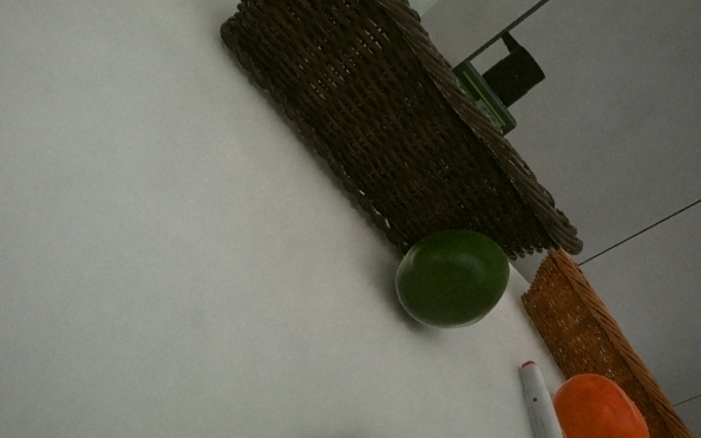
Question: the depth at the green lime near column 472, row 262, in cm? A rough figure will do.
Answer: around 27 cm

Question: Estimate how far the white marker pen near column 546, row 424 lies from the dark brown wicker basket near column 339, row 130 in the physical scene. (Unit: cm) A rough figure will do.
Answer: around 26 cm

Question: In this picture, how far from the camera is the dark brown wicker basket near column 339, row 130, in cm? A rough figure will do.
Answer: around 33 cm

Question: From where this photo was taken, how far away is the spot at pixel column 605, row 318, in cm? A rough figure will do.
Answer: around 51 cm

